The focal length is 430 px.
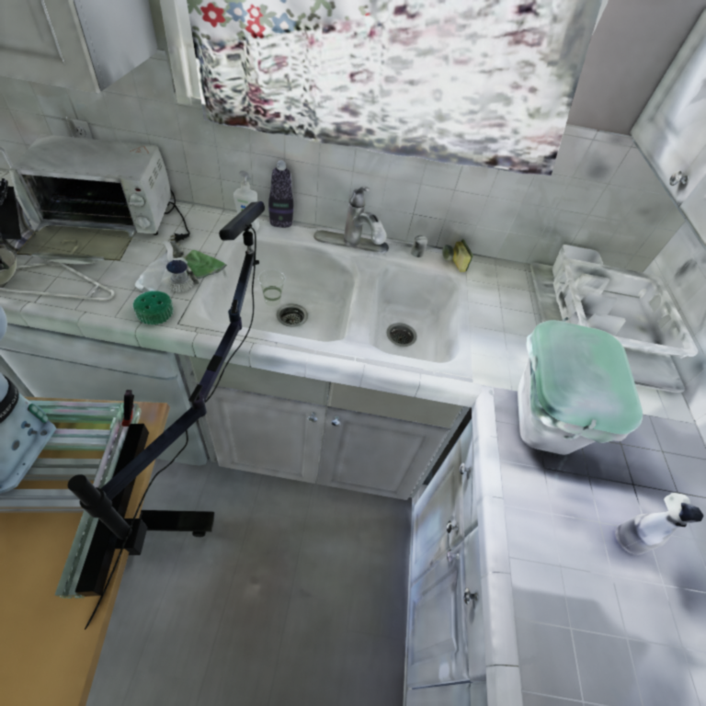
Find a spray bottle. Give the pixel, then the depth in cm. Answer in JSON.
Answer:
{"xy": [647, 526], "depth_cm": 87.9}

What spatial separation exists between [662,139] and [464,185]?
1.696 ft

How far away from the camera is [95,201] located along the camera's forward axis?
1.397 metres

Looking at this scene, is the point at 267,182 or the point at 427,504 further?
the point at 427,504

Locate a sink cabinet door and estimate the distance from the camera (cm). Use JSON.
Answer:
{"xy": [379, 445], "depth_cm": 147.4}

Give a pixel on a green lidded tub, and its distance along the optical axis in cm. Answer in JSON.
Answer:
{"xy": [578, 387], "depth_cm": 90.8}

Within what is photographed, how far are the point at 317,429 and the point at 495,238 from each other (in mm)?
915

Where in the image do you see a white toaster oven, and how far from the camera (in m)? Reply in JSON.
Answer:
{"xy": [84, 199], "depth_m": 1.421}

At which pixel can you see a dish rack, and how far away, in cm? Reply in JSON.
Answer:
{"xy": [580, 267], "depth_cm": 141.8}

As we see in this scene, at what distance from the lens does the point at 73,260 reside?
125.4 centimetres

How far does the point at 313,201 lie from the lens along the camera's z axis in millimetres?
1491

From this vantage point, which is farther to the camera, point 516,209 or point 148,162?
point 516,209

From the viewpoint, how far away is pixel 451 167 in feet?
4.396

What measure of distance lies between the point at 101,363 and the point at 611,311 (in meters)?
1.612

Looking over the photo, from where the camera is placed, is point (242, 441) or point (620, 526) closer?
point (620, 526)

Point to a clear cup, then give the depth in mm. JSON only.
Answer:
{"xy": [276, 279], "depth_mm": 1536}

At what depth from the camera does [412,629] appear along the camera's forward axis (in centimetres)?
147.1

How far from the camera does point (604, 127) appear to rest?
120.4 cm

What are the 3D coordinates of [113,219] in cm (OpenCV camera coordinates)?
(-77.0, -43.0, 137.3)

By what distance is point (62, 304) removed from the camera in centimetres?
118.3

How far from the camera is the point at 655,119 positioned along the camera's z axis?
110.1 cm

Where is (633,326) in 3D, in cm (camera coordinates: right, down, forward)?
(90.0, -8.4, 136.9)

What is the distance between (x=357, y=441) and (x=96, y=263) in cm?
100.1
